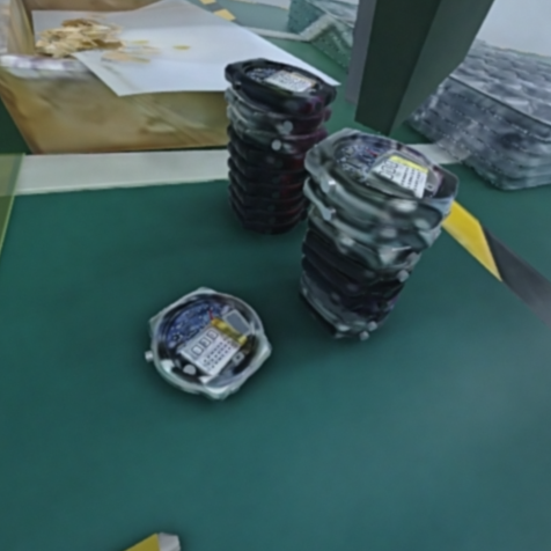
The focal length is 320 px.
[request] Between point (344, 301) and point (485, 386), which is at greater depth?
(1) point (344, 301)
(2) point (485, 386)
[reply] (2)
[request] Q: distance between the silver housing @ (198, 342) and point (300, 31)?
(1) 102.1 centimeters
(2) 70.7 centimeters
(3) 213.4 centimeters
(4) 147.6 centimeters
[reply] (2)
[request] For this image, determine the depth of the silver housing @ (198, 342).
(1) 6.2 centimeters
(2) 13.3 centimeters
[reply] (2)
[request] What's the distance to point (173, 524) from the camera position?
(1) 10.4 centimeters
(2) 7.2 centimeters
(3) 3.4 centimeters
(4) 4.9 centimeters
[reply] (1)
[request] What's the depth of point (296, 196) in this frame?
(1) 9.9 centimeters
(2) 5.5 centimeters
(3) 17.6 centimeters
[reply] (3)
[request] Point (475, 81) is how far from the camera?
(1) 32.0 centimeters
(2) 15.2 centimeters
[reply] (1)
